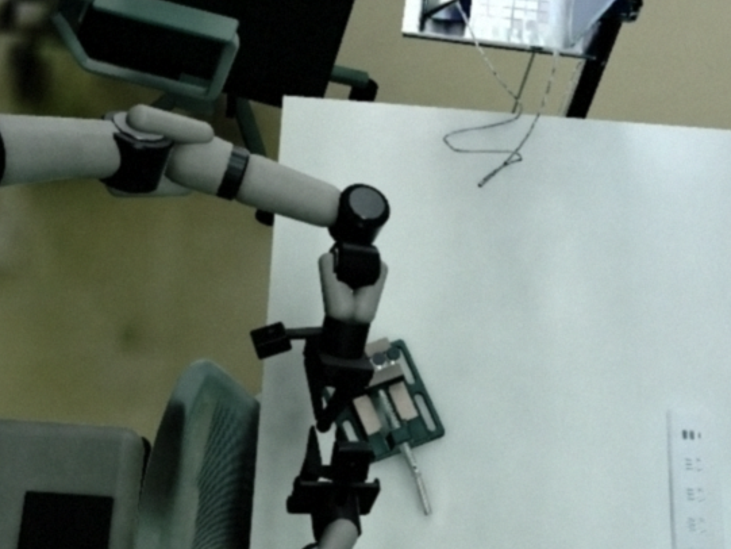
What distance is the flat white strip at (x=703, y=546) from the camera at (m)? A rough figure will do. 1.9 m.
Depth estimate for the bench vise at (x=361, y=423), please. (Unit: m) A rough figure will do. 1.9 m.
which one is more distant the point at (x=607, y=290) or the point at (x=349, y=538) The point at (x=607, y=290).
